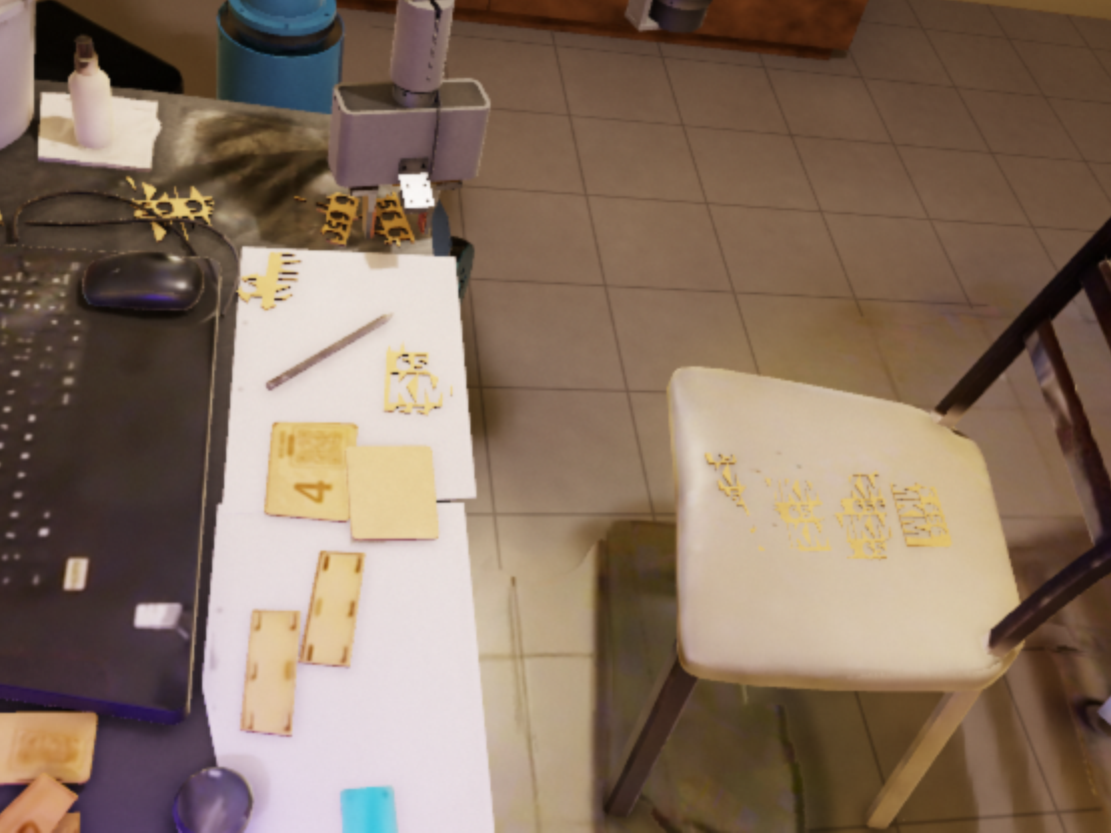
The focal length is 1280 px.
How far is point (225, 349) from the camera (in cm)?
111.7
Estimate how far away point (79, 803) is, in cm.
82.7
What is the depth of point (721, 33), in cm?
305.7
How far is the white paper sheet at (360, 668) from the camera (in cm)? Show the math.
True size ≈ 19.5 cm
Endpoints: (204, 670), (478, 667)
Apparent size = sqrt((478 - 204)^2 + (670 - 667)^2) = 274 px
Distance = focal length * true size / apparent size = 1280 * 19.5 / 274 = 91.1 cm
